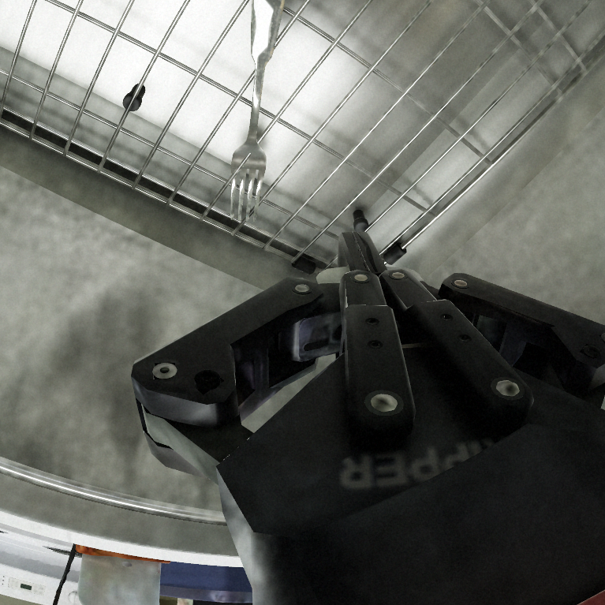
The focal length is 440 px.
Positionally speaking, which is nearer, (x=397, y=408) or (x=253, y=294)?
(x=397, y=408)

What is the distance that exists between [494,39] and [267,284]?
0.25 meters

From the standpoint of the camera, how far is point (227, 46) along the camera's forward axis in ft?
0.74

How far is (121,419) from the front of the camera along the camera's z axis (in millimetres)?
219

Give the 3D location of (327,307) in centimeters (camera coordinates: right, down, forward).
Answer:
(0.7, 0.1, 12.3)

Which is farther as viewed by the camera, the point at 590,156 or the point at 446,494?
the point at 590,156

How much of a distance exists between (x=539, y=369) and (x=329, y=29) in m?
0.22

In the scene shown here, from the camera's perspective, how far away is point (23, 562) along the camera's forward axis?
4.186ft

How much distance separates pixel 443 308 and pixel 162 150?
220 mm

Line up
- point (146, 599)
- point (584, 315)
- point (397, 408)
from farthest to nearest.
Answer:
point (146, 599), point (584, 315), point (397, 408)

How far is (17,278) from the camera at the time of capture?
213 mm

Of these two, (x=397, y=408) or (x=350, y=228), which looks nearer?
(x=397, y=408)

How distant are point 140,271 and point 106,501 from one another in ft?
0.48

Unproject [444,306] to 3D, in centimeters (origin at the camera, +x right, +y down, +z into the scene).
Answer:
(3.5, 0.2, 10.5)

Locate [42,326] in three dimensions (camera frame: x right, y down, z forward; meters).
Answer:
(-0.142, 0.019, 0.212)

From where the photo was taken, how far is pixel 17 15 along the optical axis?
0.615ft

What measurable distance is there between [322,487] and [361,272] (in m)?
0.07

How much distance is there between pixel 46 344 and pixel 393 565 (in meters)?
0.22

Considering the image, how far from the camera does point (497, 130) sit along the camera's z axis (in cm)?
28.0

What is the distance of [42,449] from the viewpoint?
183 mm

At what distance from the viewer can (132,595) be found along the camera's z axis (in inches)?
17.59

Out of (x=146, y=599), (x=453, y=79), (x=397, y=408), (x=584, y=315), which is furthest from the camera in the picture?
(x=146, y=599)

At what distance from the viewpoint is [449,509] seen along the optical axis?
0.139ft
